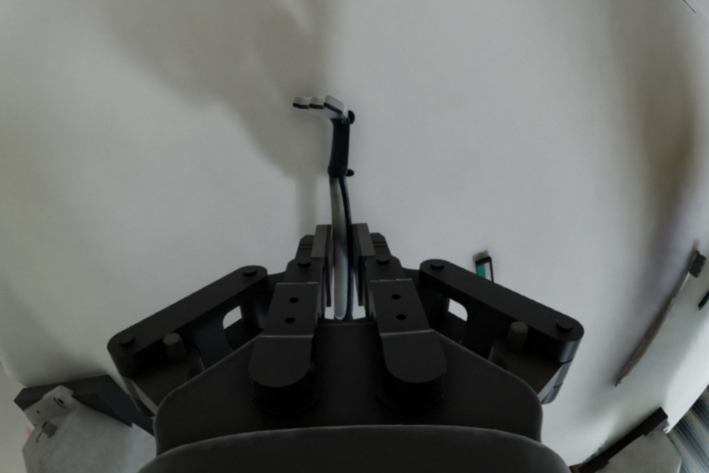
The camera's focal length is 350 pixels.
In the wrist camera view, aligning the jaws with the toothbrush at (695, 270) takes a move of 35.6 centimetres right and 5.6 centimetres down.
The toothbrush lies ahead of the gripper tips, along the gripper axis, by 3.7 centimetres.
